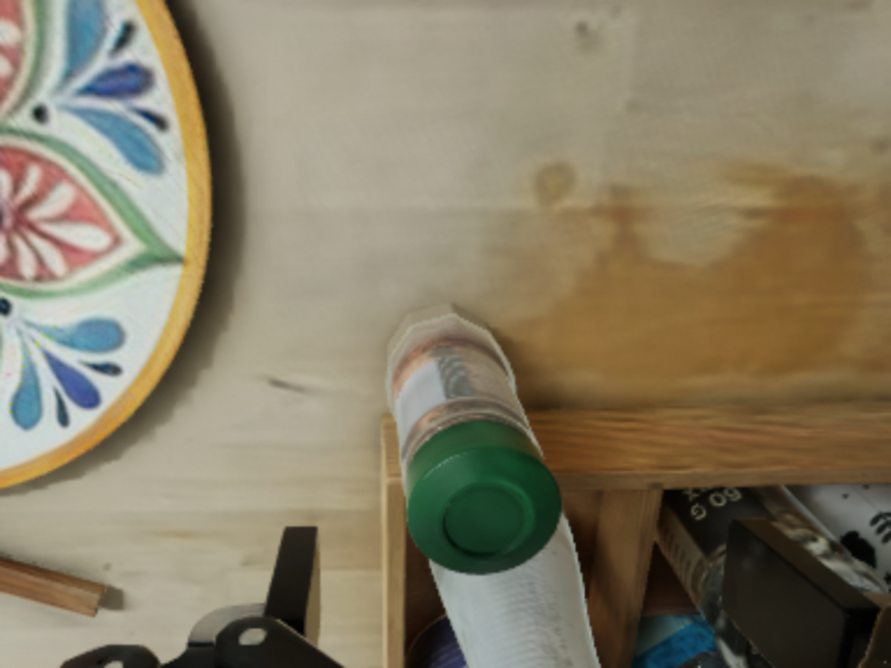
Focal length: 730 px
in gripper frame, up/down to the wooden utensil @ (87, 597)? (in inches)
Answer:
down by 4.0 inches
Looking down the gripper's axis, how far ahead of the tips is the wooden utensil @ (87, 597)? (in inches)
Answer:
about 5.7 inches
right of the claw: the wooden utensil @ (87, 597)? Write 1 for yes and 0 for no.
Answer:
0
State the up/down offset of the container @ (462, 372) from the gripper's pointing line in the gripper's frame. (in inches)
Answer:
up by 0.9 inches
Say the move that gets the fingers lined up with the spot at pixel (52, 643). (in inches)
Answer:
left by 7.3 inches, then down by 5.4 inches
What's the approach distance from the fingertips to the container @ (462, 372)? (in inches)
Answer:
about 2.7 inches
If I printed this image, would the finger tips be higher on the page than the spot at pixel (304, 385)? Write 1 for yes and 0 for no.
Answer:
0
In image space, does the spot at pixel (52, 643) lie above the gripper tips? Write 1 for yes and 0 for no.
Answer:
0
